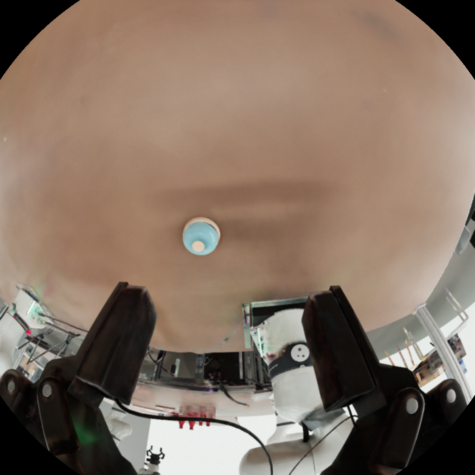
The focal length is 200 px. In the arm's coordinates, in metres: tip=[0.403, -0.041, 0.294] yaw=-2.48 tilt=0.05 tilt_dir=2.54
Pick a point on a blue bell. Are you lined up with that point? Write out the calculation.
Blue bell: at (195, 229)
Spot straight below the gripper: (232, 175)
Gap right in the picture ≈ -0.059 m
Gap up in the picture ≈ -0.079 m
Picture right, in the arm's axes = (cos(yaw), sin(yaw)) = (cos(-2.48), sin(-2.48)) = (-0.789, -0.614)
Picture up, in the arm's axes = (-sin(yaw), cos(yaw)) = (0.614, -0.789)
Move = gap right × picture right + gap up × picture up = -0.059 × (-0.789, -0.614) + (-0.079) × (0.614, -0.789) = (-0.002, 0.099) m
Goal = tip + move = (0.403, -0.041) + (-0.002, 0.099) = (0.401, 0.058) m
Length of the move = √((-0.002)² + 0.099²) = 0.099 m
Lined up (within 0.02 m)? 0.099 ≥ 0.02, so no
